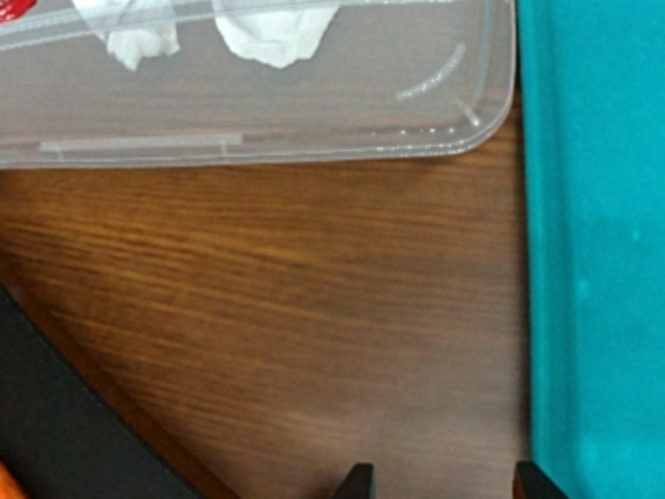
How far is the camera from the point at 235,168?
26.2 centimetres

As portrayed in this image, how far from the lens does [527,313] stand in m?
0.218

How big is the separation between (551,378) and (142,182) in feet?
0.612

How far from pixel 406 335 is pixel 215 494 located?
0.088 meters

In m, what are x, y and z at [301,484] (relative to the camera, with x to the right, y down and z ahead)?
(-0.013, 0.086, 0.222)

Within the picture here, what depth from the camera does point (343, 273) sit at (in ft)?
0.783

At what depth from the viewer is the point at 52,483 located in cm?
24.3

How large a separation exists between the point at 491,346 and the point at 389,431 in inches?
1.85

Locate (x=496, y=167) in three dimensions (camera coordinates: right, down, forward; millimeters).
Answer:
(62, -31, 234)

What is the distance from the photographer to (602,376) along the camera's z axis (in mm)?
201

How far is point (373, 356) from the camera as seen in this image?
22.8 cm

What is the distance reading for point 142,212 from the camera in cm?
26.8

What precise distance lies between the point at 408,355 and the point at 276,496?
7.2 centimetres

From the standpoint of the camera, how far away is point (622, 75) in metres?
0.227

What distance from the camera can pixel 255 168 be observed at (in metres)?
0.259

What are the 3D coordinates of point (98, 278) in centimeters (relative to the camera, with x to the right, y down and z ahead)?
(-10.2, 1.4, 26.5)
